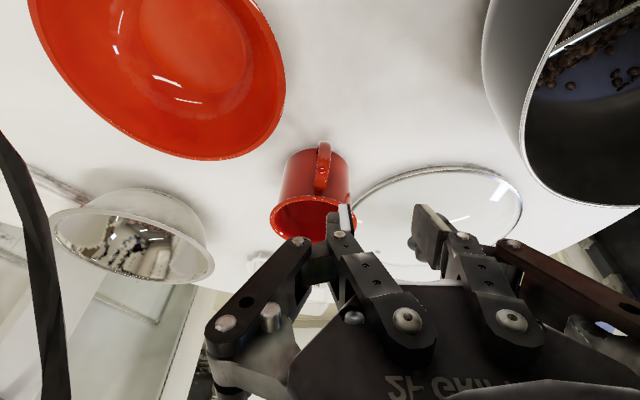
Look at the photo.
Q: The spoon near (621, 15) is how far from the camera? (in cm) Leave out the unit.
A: 19.2
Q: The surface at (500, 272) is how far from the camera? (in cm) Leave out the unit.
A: 9.0
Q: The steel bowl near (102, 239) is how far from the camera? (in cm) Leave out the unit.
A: 40.9
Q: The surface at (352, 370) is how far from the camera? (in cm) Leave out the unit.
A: 6.5
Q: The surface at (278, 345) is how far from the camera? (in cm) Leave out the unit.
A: 7.8
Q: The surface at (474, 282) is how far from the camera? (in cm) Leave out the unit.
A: 8.6
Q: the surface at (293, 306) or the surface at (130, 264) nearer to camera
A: surface at (293, 306)
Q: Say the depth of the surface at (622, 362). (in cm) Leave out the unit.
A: 7.3
